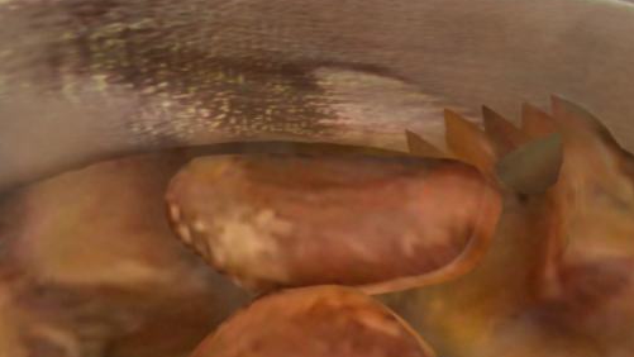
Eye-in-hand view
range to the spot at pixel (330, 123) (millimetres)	218
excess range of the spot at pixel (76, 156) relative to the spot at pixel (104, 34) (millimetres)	62
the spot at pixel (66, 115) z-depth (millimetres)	196
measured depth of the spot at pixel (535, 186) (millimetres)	231
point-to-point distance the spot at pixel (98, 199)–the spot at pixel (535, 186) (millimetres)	85
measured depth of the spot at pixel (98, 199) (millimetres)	221
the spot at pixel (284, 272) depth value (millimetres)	214
